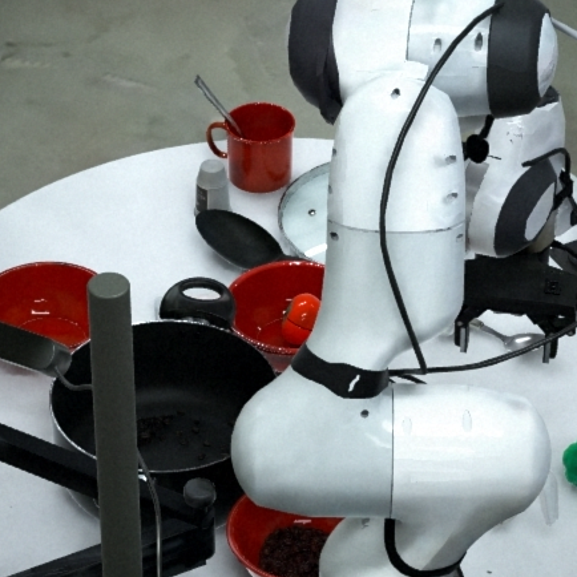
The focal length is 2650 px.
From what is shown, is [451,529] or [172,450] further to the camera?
[172,450]

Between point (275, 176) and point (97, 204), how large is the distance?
218mm

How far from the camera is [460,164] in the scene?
206.4 cm

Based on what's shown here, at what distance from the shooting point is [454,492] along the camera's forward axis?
82.51 inches

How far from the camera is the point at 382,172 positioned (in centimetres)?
203.3

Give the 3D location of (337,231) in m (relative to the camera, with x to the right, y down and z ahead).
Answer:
(0.038, -0.044, 2.069)

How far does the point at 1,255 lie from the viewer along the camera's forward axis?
3.127 meters

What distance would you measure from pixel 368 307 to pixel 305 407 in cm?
9.7

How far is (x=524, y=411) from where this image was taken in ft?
6.929

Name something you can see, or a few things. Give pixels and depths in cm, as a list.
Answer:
- red mug (271, 148): 318.5 cm
- black serving spoon (228, 237): 313.0 cm
- red tomato (302, 334): 294.6 cm

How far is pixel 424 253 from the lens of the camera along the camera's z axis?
80.67 inches

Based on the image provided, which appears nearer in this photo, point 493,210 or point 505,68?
point 505,68

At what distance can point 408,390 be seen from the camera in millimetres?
2121

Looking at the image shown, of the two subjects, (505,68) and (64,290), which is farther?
(64,290)

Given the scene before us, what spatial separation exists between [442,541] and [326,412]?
0.491 ft

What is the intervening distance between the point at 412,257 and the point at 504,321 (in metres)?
1.002

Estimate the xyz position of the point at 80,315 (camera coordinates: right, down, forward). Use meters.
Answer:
(-0.237, 0.031, 3.022)

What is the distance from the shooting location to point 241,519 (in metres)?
2.710
